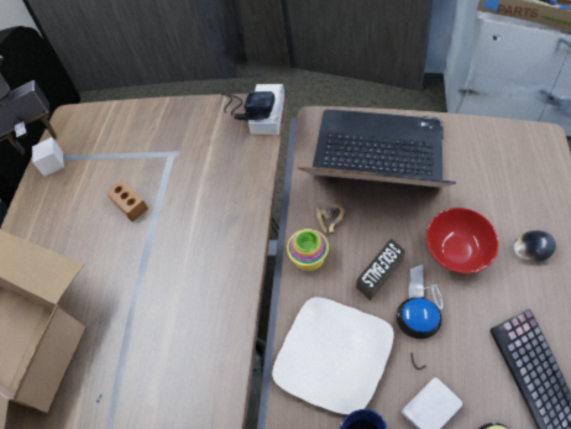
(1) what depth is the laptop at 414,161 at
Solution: 112.6 centimetres
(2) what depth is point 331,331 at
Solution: 92.6 centimetres
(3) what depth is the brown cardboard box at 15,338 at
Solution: 93.2 centimetres
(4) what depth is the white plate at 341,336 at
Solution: 91.8 centimetres
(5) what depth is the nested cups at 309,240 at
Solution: 99.0 centimetres
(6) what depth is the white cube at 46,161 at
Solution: 115.7 centimetres
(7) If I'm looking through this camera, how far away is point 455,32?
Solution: 215.4 centimetres
